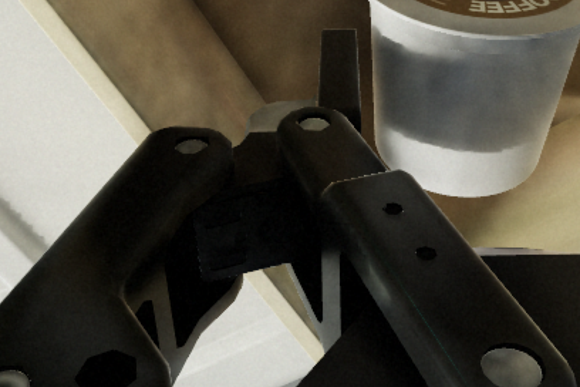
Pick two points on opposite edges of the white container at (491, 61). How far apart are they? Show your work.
True span ≈ 4.1 cm
Opposite edges: (371, 7), (561, 93)
Apparent span = √((561 - 371)² + (93 - 7)²) = 209 px
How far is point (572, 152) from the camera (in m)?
0.193
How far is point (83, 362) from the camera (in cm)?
8.1
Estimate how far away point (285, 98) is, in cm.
20.2
